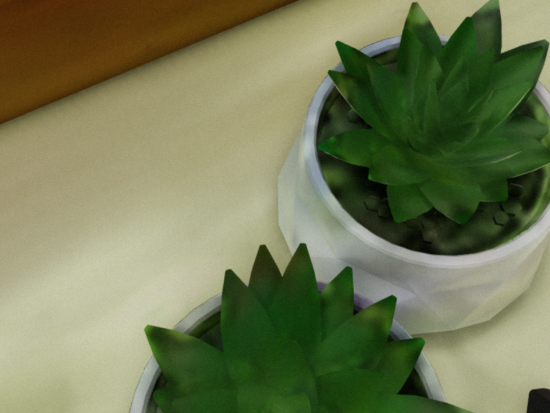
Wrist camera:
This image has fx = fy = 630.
What's the left/right, up/down, in/out move that gets the jaws onto the spot at <121, 4>? Give it in cm. Spell it out.
four centimetres to the left, six centimetres up and nine centimetres forward

how far in front of the tool tip is the spot at <451, 400>, along the approach
Give it in cm. Spell it out.
three centimetres

The spot at <451, 400> sideways from the fingers: how far? Give it in cm. Spell it out.
four centimetres to the right

